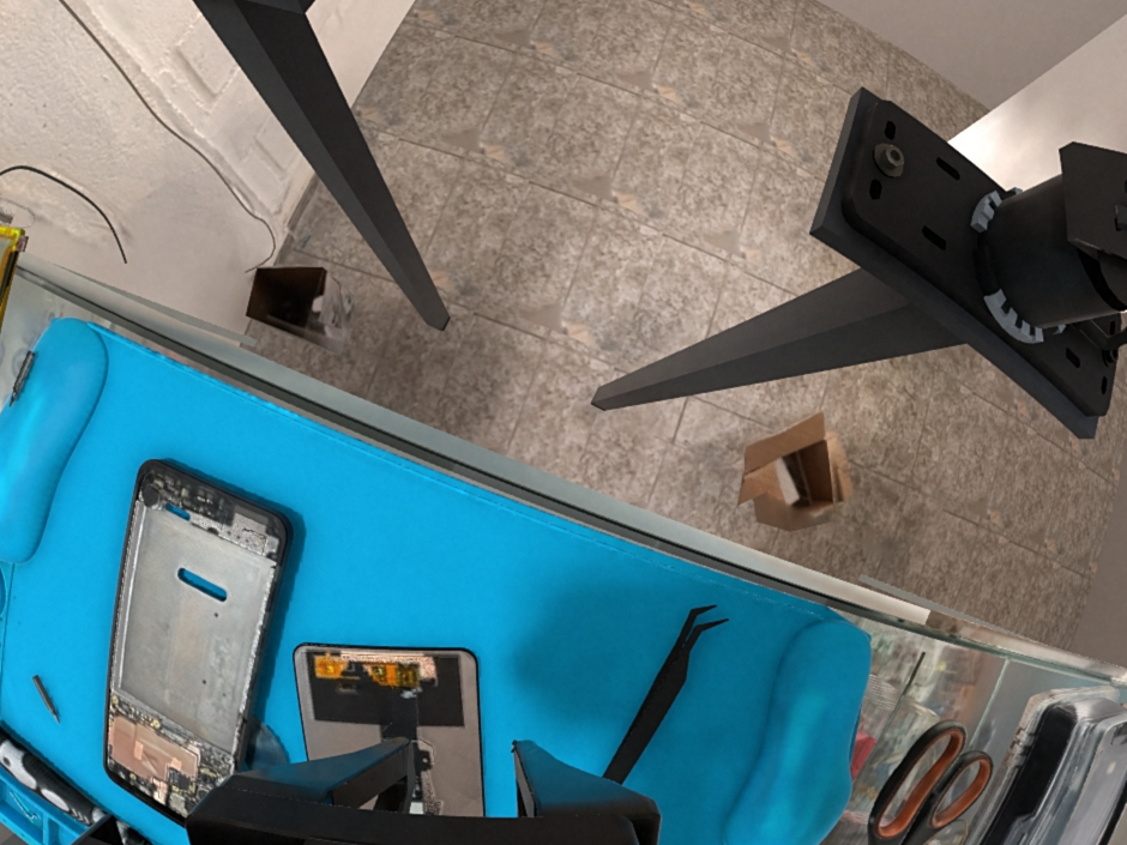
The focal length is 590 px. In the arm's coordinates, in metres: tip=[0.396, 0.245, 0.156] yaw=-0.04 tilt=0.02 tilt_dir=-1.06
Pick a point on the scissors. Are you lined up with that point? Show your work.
Scissors: pixel (905, 838)
Where the gripper would land: (476, 672)
Error right in the picture: about 0.222 m
Error up in the picture: about -0.131 m
Picture right, in the arm's axes = (cos(yaw), sin(yaw)) = (cos(-0.04), sin(-0.04)) = (0.999, -0.040)
Picture up, in the arm's axes = (-sin(yaw), cos(yaw)) = (0.040, 0.999)
Move = error right * picture right + error up * picture up = 0.222 * (0.999, -0.040) + (-0.131) * (0.040, 0.999) = (0.217, -0.140) m
New position = tip + move = (0.396, 0.245) + (0.217, -0.140) = (0.613, 0.105) m
Length of the move = sqrt(0.217^2 + (-0.140)^2) = 0.258 m
Lined up (within 0.02 m)? 0.258 >= 0.02, so no
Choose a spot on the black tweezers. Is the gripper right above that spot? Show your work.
Black tweezers: pixel (640, 738)
Where the gripper would land: (476, 672)
Error right in the picture: about 0.064 m
Error up in the picture: about -0.031 m
Picture right, in the arm's axes = (cos(yaw), sin(yaw)) = (cos(-0.04), sin(-0.04)) = (0.999, -0.040)
Picture up, in the arm's axes = (-sin(yaw), cos(yaw)) = (0.040, 0.999)
Move = error right * picture right + error up * picture up = 0.064 * (0.999, -0.040) + (-0.031) * (0.040, 0.999) = (0.063, -0.034) m
New position = tip + move = (0.396, 0.245) + (0.063, -0.034) = (0.459, 0.211) m
Length of the move = sqrt(0.063^2 + (-0.034)^2) = 0.072 m
Lined up (within 0.02 m)? 0.072 >= 0.02, so no
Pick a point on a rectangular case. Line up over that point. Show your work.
Rectangular case: pixel (1040, 700)
Where the gripper would land: (476, 672)
Error right in the picture: about 0.308 m
Error up in the picture: about -0.066 m
Picture right, in the arm's axes = (cos(yaw), sin(yaw)) = (cos(-0.04), sin(-0.04)) = (0.999, -0.040)
Picture up, in the arm's axes = (-sin(yaw), cos(yaw)) = (0.040, 0.999)
Move = error right * picture right + error up * picture up = 0.308 * (0.999, -0.040) + (-0.066) * (0.040, 0.999) = (0.305, -0.078) m
New position = tip + move = (0.396, 0.245) + (0.305, -0.078) = (0.701, 0.167) m
Length of the move = sqrt(0.305^2 + (-0.078)^2) = 0.315 m
Already lined up (within 0.02 m)? 0.315 >= 0.02, so no
